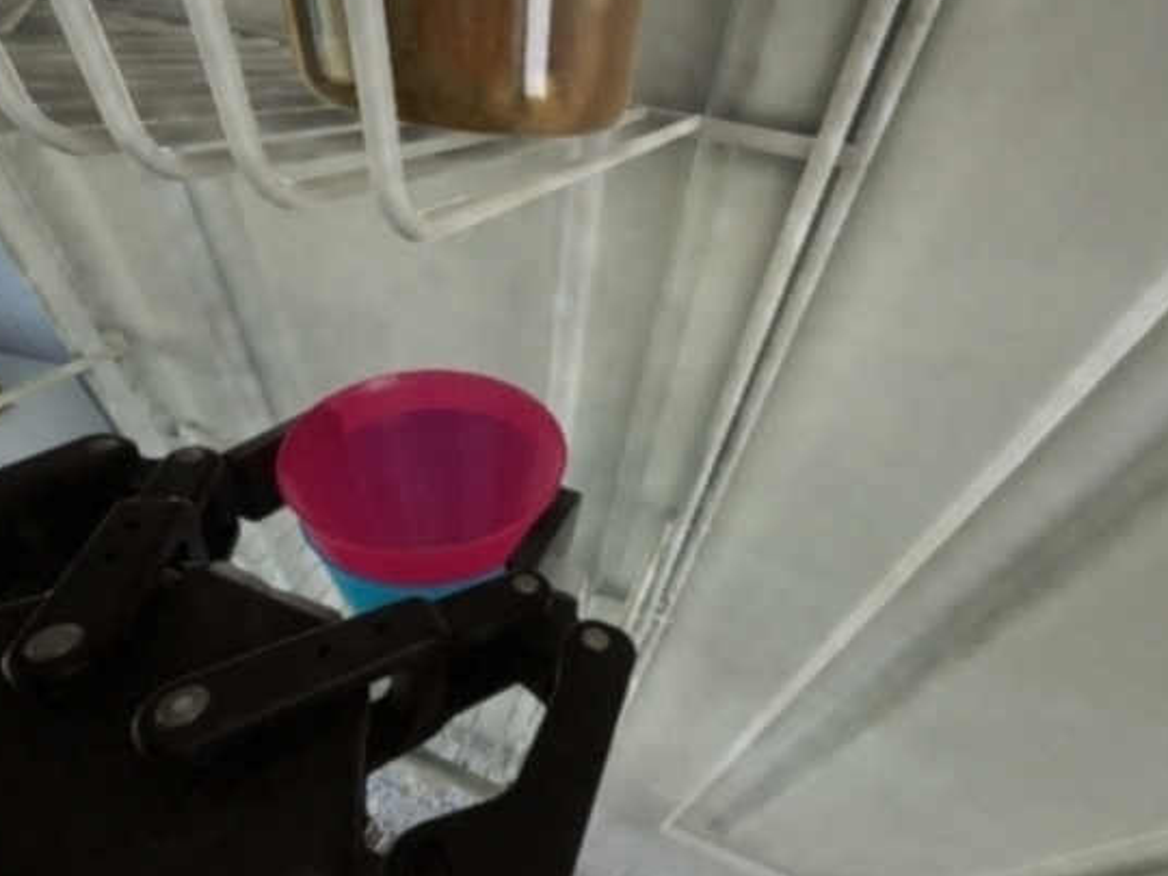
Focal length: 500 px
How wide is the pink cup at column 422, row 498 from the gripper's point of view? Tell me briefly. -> 7.9cm or so.
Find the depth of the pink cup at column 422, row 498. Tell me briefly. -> Maybe 19.6cm.
